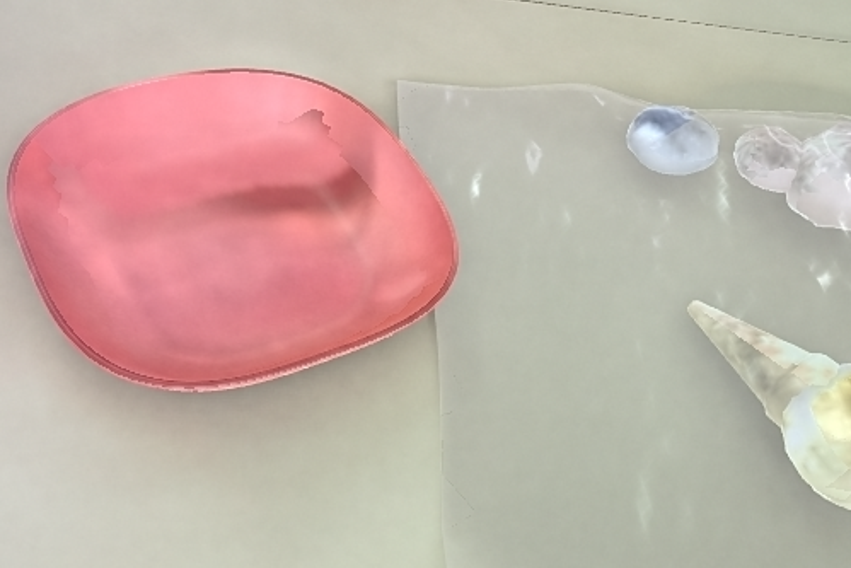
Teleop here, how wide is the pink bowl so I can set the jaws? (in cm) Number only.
14.4
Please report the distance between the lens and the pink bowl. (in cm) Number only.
29.7
